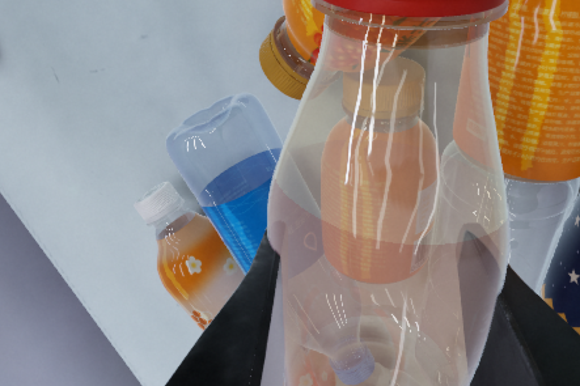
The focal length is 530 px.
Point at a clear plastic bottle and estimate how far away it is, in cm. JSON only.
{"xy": [359, 212], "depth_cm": 12.1}
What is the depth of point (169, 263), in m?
0.379
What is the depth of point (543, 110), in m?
0.203
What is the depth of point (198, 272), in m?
0.375
